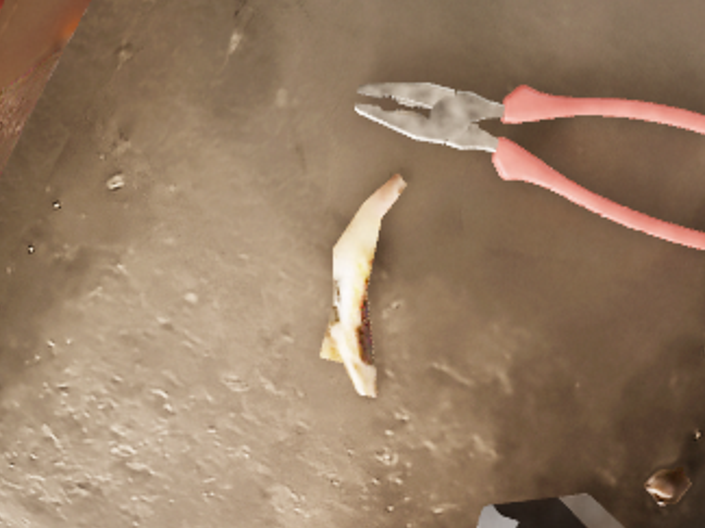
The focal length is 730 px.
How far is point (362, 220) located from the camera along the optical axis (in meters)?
0.396

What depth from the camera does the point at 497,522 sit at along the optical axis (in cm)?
8.7

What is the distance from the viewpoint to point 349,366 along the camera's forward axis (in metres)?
0.409

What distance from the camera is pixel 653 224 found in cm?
38.0

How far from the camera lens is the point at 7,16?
0.920 feet

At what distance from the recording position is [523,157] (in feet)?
1.241

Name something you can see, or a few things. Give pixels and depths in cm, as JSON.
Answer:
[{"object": "red handled pliers", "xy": [444, 101], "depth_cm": 37.8}, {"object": "long thin curved scrap", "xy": [353, 318], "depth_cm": 40.3}]

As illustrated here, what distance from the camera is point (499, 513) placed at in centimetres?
8.6
